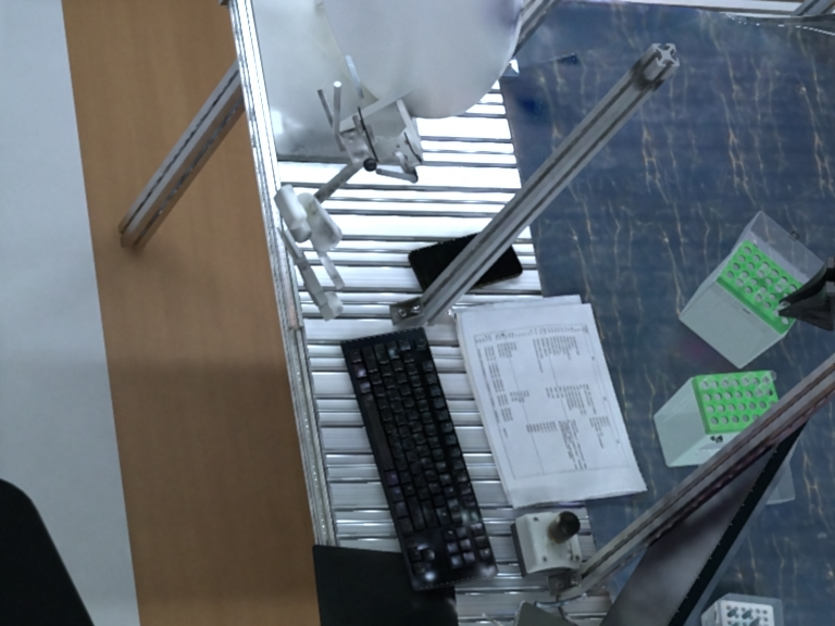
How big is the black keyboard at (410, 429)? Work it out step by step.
Real span ~ 36.3 cm
Edges: (382, 333), (457, 584)
Span in the image = sqrt((457 - 382)**2 + (584 - 333)**2) = 262 px
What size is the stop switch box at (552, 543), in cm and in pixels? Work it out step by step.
Real span ~ 8.7 cm
Edges: (514, 547), (578, 541)
Span in the image = sqrt((578 - 514)**2 + (547 - 541)**2) = 64 px
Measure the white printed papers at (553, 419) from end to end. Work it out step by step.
Real span ~ 30.0 cm
Edges: (516, 301), (579, 499)
Span in the image = sqrt((579 - 516)**2 + (499 - 301)**2) = 208 px
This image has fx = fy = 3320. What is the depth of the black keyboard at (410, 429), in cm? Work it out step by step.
Distance from the camera = focal length * real span / span in the image = 3320 * 36.3 / 262 = 460.0 cm
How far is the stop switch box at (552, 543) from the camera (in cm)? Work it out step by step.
Distance from the camera = focal length * real span / span in the image = 3320 * 8.7 / 64 = 451.3 cm
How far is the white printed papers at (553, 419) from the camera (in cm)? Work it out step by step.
Distance from the camera = focal length * real span / span in the image = 3320 * 30.0 / 208 = 478.8 cm
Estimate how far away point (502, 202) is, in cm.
470.2
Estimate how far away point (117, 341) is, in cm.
522.0
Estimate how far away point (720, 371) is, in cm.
472.3
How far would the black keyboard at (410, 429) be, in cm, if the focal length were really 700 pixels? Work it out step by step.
Distance from the camera = focal length * real span / span in the image = 700 * 36.3 / 262 = 97.0 cm
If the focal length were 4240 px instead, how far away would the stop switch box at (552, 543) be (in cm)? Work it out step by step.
Distance from the camera = focal length * real span / span in the image = 4240 * 8.7 / 64 = 576.4 cm
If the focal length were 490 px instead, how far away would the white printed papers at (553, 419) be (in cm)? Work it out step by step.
Distance from the camera = focal length * real span / span in the image = 490 * 30.0 / 208 = 70.7 cm
